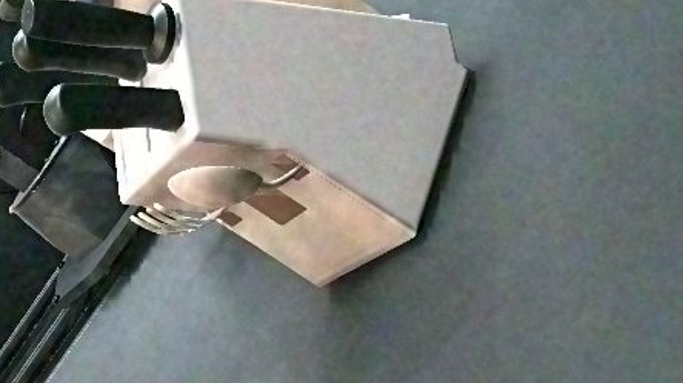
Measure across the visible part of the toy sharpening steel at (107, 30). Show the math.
Actual size: about 5.7 cm
Edges: (21, 27), (175, 33)
Size in the image = sqrt((175 - 21)^2 + (33 - 27)^2) = 154 px
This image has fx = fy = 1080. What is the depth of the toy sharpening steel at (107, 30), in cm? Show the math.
Distance from the camera = focal length * actual size / size in the image = 1080 * 5.7 / 154 = 40.0 cm
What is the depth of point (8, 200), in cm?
110.8
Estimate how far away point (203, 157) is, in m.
0.410
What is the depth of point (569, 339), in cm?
30.6
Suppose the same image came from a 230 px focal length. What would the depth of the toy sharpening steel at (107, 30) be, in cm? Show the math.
Distance from the camera = focal length * actual size / size in the image = 230 * 5.7 / 154 = 8.5 cm
